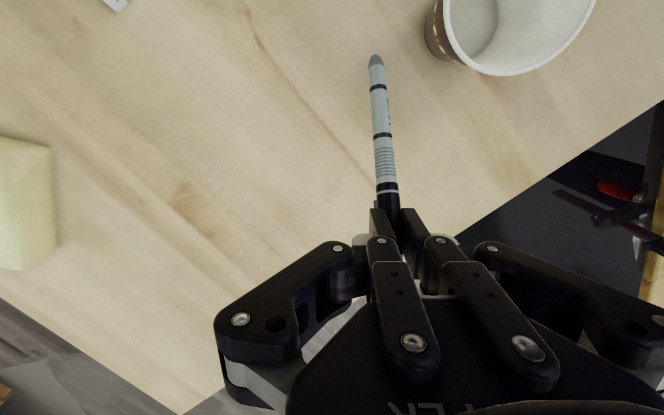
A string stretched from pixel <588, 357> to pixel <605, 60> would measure 332 millimetres.
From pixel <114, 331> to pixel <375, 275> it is 481 millimetres.
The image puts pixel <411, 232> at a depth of 143 millimetres.
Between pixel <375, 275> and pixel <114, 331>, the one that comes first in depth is pixel <375, 275>.
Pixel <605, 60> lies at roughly 284 millimetres from the camera.
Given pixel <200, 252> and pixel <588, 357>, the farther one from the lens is pixel <200, 252>.
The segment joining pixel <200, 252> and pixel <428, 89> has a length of 315 millimetres.
